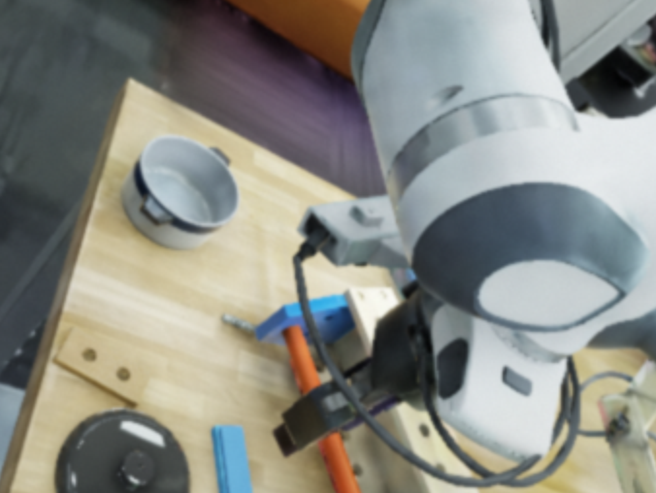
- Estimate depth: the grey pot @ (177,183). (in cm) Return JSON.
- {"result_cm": 88.5}
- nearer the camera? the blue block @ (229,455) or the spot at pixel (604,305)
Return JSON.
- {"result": "spot at pixel (604,305)"}
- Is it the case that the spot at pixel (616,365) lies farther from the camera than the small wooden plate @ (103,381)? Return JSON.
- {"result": true}
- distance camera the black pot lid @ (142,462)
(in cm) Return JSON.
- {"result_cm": 63.9}
